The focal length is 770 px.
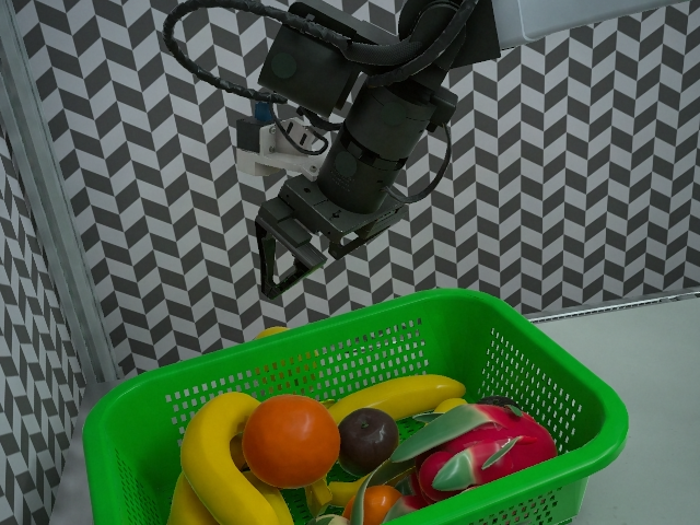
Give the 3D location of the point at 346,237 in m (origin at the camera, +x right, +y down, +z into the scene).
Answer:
(-0.004, -0.027, 0.848)

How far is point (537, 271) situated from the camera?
901mm

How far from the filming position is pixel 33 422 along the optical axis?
2.197 feet

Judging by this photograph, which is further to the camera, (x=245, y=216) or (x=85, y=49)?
(x=245, y=216)

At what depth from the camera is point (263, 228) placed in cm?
61.2

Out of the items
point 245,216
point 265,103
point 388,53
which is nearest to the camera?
point 388,53

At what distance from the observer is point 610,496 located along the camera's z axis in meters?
0.612

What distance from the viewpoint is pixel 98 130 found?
75.5cm

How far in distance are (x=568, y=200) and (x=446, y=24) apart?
417mm

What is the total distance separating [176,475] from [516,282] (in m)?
0.448

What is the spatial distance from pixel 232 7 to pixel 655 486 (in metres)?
0.486

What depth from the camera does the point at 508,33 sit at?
51.5cm

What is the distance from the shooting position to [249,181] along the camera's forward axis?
2.631 feet

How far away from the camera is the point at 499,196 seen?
33.54 inches

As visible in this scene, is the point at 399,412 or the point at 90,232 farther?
the point at 90,232

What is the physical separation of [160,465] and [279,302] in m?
0.262

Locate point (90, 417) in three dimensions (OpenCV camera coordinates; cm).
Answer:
(-20.2, 12.0, 60.3)

